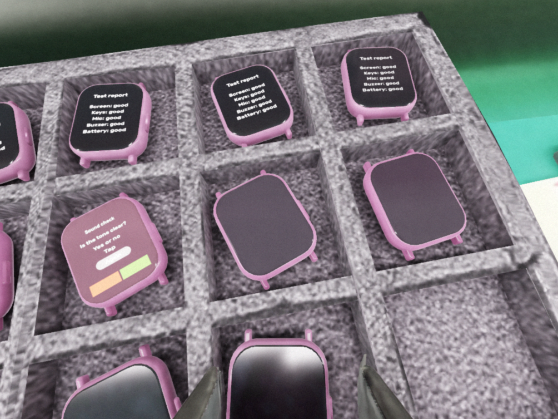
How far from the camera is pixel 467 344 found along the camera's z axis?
0.374 ft

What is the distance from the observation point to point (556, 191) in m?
0.229

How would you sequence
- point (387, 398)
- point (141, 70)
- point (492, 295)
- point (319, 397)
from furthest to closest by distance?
point (141, 70)
point (492, 295)
point (319, 397)
point (387, 398)

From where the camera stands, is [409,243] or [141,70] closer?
[409,243]

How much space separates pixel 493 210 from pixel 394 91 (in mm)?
76

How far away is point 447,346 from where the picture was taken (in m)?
0.114

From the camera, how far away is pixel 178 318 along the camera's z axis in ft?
0.349

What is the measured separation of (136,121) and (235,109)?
5.1 cm

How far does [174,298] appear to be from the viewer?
0.123m

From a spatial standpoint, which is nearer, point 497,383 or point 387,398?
point 387,398

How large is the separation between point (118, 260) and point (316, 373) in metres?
0.093

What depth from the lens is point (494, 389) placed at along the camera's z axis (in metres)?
0.108

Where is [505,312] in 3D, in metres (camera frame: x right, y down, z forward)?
(0.101, 0.046, 0.118)

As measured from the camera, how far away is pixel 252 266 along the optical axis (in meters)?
0.112

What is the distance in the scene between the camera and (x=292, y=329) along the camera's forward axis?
0.117m

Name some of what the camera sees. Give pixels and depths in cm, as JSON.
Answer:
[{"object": "pink watch", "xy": [274, 226], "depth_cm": 11.8}]

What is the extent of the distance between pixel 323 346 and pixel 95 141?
0.147m

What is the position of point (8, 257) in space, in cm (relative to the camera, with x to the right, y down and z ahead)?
(-12.4, 2.2, 12.3)
